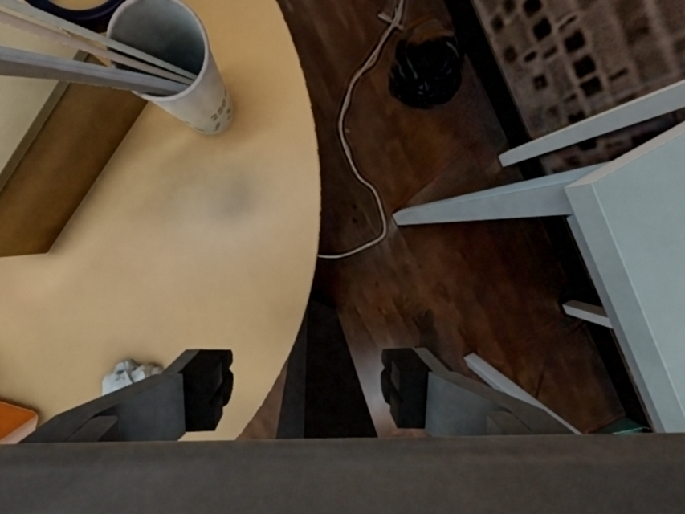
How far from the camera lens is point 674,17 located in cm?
63.7

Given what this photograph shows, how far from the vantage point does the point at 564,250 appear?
3.901 ft

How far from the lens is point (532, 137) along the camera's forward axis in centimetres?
104.7

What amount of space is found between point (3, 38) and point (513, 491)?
15.04 inches

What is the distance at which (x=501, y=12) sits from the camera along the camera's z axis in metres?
0.90

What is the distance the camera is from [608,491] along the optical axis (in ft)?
0.11

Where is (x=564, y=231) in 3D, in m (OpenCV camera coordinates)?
(0.883, -0.104, 1.138)

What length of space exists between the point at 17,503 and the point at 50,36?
0.849ft

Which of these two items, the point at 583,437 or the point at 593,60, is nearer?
the point at 583,437

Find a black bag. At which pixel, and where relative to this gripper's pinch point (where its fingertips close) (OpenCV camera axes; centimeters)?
(430, 85), offset (31.6, -68.0, 87.5)

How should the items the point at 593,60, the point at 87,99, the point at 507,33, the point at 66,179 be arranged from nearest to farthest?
1. the point at 87,99
2. the point at 66,179
3. the point at 593,60
4. the point at 507,33

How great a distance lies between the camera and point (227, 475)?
2.8 cm

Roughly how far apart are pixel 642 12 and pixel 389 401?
1.08 metres

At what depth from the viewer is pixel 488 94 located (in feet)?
3.58

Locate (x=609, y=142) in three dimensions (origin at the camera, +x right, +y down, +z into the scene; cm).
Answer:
(78.6, -34.8, 85.6)

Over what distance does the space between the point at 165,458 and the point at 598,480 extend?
0.180 ft

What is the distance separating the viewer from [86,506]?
0.02 meters

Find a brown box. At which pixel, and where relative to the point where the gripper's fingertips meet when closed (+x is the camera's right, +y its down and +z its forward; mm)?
(87,124), offset (-243, -170, 123)

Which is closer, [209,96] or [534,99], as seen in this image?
[209,96]
